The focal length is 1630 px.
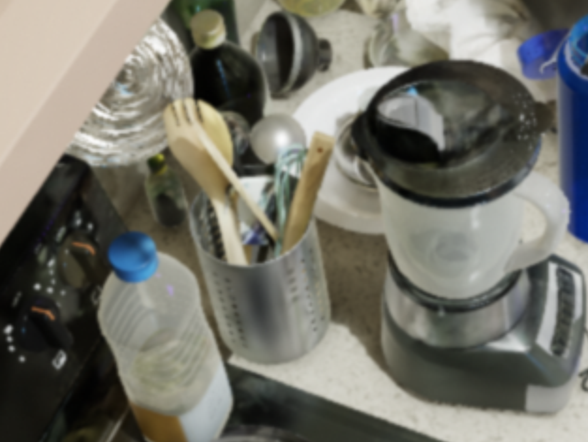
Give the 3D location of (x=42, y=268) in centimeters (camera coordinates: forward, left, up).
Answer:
(140.1, 21.6, -4.0)

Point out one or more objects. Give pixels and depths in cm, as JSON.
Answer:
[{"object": "black lid", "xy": [468, 151], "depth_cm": 138.1}, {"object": "blender jar", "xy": [466, 251], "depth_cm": 141.1}, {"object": "clear bottle", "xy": [158, 303], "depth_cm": 138.1}]

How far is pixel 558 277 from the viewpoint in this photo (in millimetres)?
1586

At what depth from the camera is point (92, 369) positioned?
1574mm

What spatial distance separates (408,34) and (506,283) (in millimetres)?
504

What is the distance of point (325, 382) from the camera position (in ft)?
5.42

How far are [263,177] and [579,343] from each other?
0.34 m

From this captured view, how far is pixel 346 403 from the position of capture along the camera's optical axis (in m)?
1.63

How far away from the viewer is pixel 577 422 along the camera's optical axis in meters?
1.59

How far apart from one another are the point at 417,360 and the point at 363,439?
0.303ft

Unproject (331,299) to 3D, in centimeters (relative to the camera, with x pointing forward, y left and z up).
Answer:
(170.9, -4.0, -8.3)

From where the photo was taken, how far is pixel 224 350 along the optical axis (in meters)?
1.63

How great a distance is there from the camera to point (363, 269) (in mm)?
1726

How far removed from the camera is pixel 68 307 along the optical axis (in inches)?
56.75

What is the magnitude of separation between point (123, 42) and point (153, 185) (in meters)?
0.76
